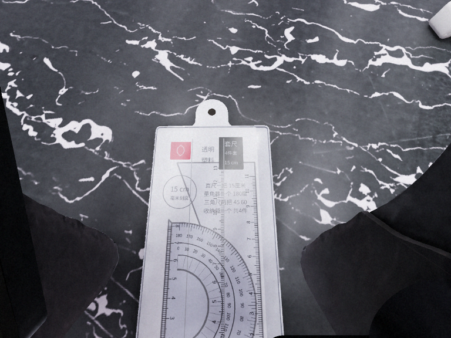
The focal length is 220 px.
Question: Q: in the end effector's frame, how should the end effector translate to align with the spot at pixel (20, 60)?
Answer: left 0.161m, up 0.105m

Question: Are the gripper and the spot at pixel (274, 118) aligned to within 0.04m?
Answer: no

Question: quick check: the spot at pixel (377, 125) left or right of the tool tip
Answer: right

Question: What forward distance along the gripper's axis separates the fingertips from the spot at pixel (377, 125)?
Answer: 0.069m

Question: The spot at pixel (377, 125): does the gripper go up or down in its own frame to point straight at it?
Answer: up

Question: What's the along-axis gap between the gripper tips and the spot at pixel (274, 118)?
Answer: 0.072m

